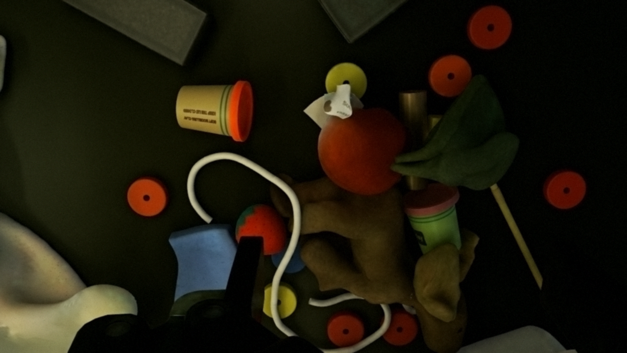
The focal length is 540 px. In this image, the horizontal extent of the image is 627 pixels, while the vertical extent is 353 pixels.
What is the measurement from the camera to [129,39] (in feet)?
1.574

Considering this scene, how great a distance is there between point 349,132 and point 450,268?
0.151 metres

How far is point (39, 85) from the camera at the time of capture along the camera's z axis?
49.0cm

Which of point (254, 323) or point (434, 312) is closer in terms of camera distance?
point (254, 323)

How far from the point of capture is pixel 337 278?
19.15 inches

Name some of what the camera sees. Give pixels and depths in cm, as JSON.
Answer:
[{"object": "brown plush toy", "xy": [372, 237], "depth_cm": 46.2}, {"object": "orange disc", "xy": [140, 208], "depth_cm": 50.8}, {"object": "white string", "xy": [283, 186], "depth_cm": 47.7}]

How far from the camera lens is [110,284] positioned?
1.772 feet

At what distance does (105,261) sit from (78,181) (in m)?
0.084

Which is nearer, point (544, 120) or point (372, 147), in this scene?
point (372, 147)

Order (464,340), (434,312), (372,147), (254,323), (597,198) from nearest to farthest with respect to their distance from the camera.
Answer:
(254,323), (372,147), (434,312), (597,198), (464,340)

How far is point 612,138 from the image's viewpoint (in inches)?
19.77

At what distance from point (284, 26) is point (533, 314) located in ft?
1.240

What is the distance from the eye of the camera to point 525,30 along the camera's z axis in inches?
18.80

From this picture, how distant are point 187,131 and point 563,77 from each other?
0.347 m

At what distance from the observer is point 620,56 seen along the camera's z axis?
19.02 inches

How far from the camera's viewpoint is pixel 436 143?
1.466ft

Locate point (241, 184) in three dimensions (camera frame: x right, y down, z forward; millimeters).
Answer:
(-69, 7, 514)

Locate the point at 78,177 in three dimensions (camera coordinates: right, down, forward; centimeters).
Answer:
(-22.4, 0.1, 51.2)
